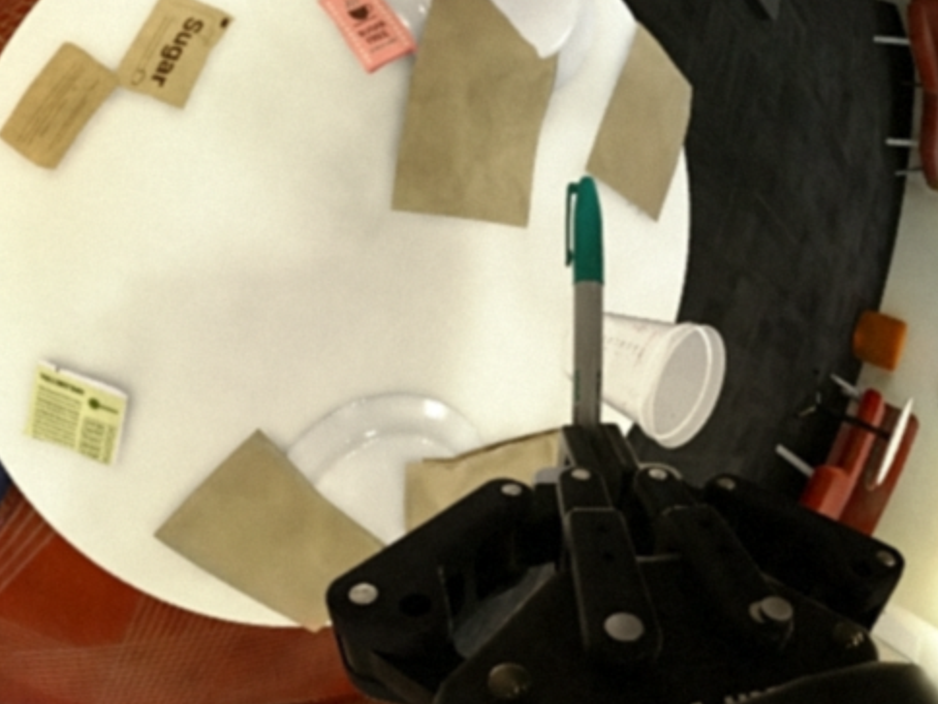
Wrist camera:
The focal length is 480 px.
range to the brown sugar packet located at (x=173, y=66) from gripper tips (centimeters)	28
the green sweetener packet located at (x=70, y=408) ahead of fingertips along the tool axis (centimeters)	3
the brown napkin located at (x=270, y=505) vert. offset from the tool axis, wrist cam (centimeters)	down: 9
the clear cup located at (x=688, y=357) left/right of gripper	right
side offset from the gripper to the brown napkin located at (x=270, y=505) (centimeters)	left: 18
end effector lateral offset to the green sweetener packet located at (x=70, y=408) (centimeters)	left: 28
